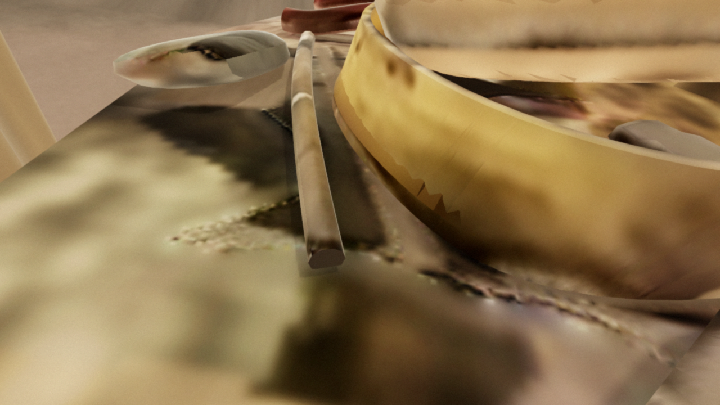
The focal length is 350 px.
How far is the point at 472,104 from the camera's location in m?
0.089

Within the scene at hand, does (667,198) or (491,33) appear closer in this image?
(667,198)

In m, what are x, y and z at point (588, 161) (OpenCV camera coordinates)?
(0.050, -0.009, 0.077)

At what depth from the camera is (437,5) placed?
0.109m

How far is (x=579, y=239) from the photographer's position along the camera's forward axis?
84 millimetres

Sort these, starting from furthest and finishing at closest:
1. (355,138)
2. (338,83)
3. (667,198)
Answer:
1. (338,83)
2. (355,138)
3. (667,198)

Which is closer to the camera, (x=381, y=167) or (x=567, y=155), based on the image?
(x=567, y=155)

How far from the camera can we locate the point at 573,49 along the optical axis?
0.104 m

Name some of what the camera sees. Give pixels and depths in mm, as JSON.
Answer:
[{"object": "flat rounded block", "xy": [216, 66], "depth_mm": 149}]

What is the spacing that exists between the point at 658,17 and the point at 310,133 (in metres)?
0.106

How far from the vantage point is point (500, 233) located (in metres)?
0.093

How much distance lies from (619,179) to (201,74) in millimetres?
156

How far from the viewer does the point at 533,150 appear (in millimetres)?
82

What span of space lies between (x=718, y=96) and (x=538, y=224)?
0.590ft

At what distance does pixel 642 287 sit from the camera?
8.9cm

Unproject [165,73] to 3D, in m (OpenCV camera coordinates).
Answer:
(-0.085, -0.056, 0.153)

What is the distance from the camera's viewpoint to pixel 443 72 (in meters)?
0.131

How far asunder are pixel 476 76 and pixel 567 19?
34 millimetres
